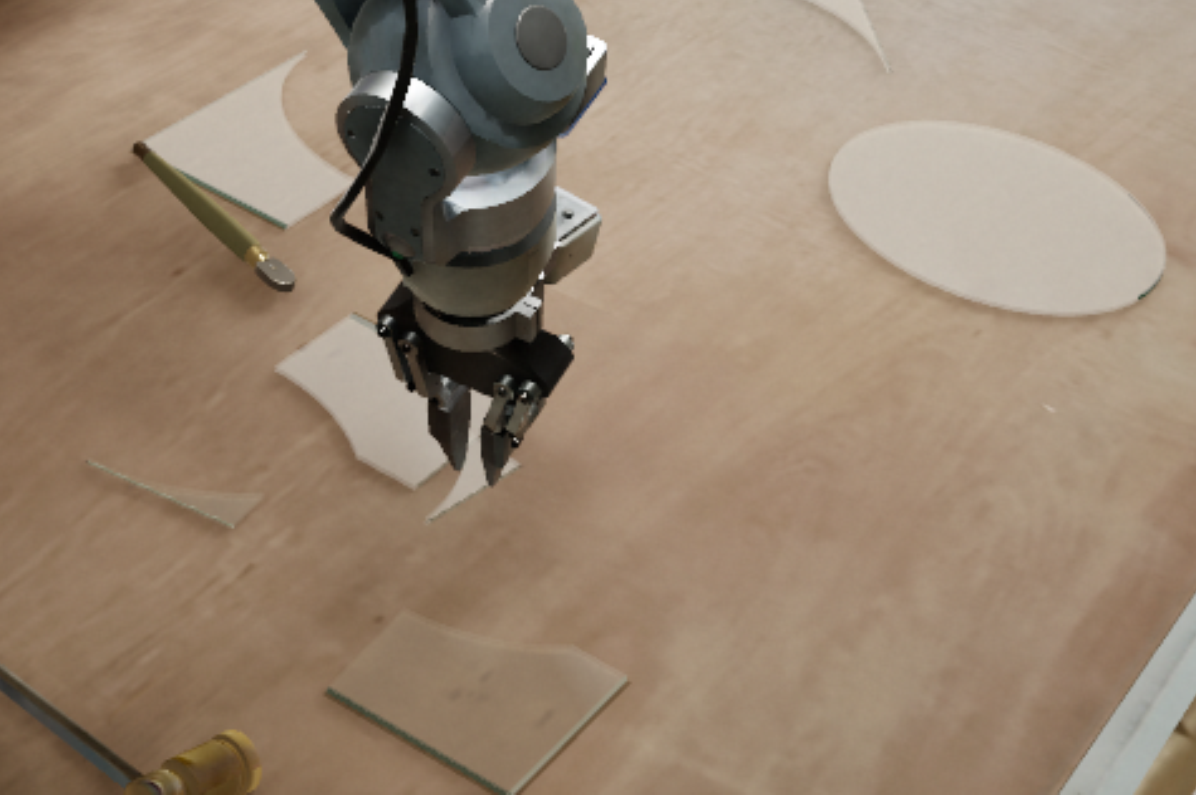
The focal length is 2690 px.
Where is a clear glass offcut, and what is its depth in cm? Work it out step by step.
Position in the image: (467, 725)
Opposite edges: (383, 631), (571, 742)
Size in pixels = √((571 - 383)² + (742 - 631)²) = 218 px
Real size ≈ 10.8 cm
Depth = focal length × real size / size in pixels = 2690 × 10.8 / 218 = 133.3 cm
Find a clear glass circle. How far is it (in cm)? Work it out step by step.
Position in the image: (970, 200)
Opposite edges: (831, 162), (1162, 273)
Size in pixels = √((1162 - 831)² + (273 - 162)²) = 349 px
Real size ≈ 22.4 cm
Depth = focal length × real size / size in pixels = 2690 × 22.4 / 349 = 172.7 cm
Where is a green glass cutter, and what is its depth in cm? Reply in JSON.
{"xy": [182, 189], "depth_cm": 156.6}
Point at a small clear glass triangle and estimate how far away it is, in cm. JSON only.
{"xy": [472, 479], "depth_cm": 134.1}
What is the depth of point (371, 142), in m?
1.075
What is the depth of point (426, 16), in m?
1.063
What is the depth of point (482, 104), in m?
1.069
